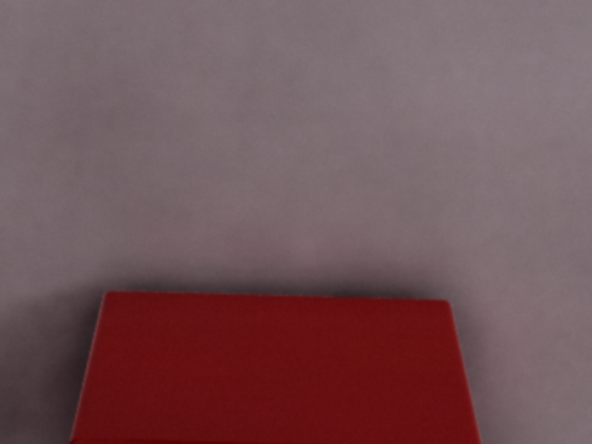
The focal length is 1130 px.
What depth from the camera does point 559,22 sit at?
90 mm

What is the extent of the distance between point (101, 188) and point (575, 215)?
41 mm

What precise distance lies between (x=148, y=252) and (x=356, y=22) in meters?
0.028

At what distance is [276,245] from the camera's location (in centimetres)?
10.1

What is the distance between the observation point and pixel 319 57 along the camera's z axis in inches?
3.60

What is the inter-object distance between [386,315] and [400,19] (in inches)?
1.02

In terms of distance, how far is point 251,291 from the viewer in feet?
0.340

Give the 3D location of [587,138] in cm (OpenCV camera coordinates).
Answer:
(2.4, -0.7, 9.6)

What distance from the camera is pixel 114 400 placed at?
0.088 meters

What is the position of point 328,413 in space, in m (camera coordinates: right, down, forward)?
(0.002, 0.015, 0.088)

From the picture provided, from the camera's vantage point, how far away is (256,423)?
0.087 metres

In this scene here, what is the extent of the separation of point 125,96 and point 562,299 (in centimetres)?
4.4

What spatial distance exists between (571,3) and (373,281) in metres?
0.030

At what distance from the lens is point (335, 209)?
99 millimetres

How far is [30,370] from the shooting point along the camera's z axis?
108mm

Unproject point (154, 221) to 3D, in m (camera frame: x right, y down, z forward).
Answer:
(-0.012, 0.000, 0.100)

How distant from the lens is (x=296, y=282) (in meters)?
0.103
